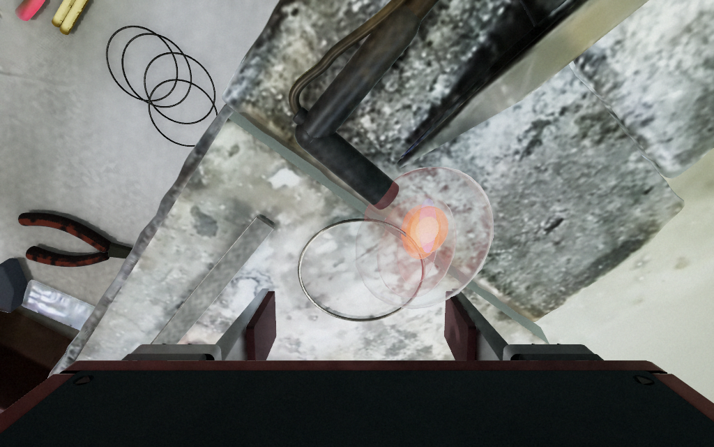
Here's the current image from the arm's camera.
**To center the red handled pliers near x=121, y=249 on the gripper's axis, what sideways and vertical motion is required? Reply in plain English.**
It's 24.5 cm to the left and 2.5 cm down in the gripper's frame.

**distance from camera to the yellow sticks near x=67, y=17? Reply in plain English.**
It's about 33.5 cm away.

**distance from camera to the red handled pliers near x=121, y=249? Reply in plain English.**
It's about 43.3 cm away.

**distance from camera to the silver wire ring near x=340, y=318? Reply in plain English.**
It's about 21.9 cm away.

